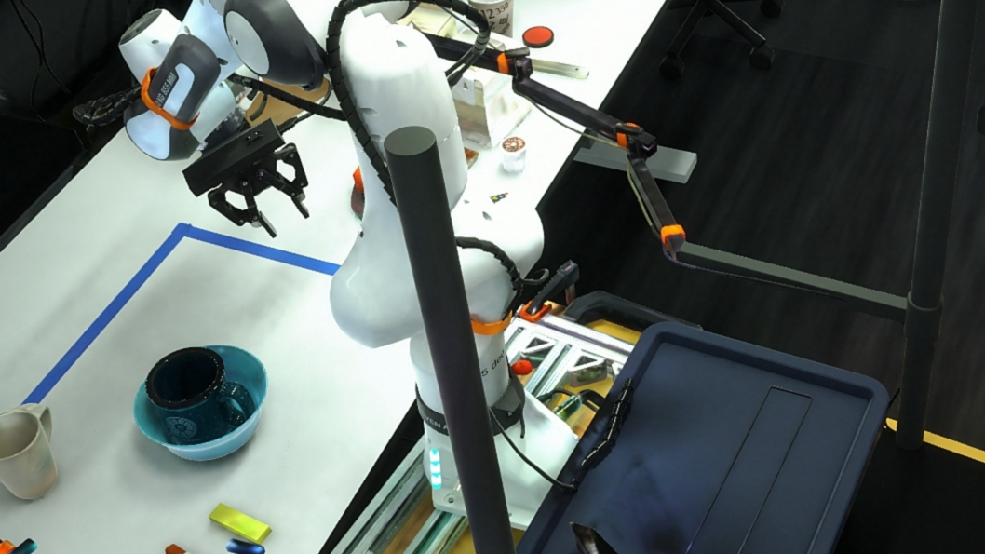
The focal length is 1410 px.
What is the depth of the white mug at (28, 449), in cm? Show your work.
Physical span ≈ 12.3 cm
Endpoints: (28, 403), (28, 499)
Span in pixels = 499 − 403 = 96 px
Depth = focal length × physical span ÷ span in pixels = 1410 × 12.3 ÷ 96 = 180.7 cm
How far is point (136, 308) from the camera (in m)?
2.090
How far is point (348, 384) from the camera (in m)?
1.954
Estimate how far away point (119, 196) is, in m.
2.281
